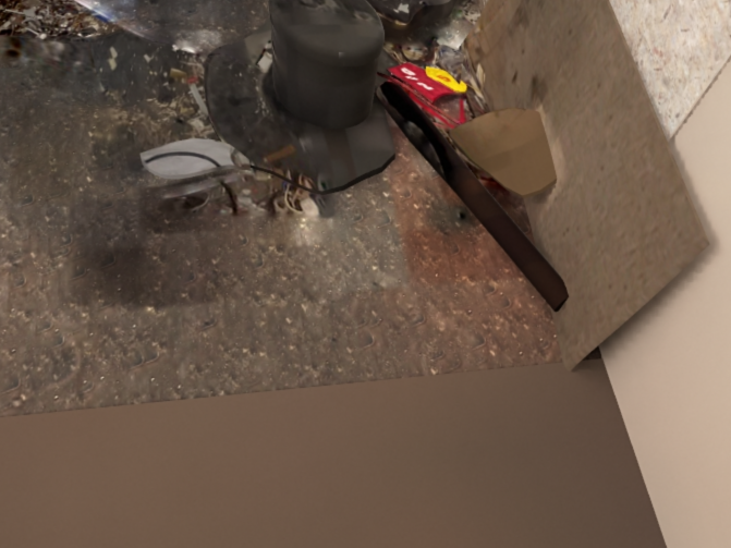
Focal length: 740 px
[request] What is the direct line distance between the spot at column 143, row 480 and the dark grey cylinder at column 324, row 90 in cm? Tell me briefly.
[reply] My estimate is 42.3 centimeters.
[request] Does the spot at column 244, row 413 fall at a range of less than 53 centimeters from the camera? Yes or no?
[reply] No
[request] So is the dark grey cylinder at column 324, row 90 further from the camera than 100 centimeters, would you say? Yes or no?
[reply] No
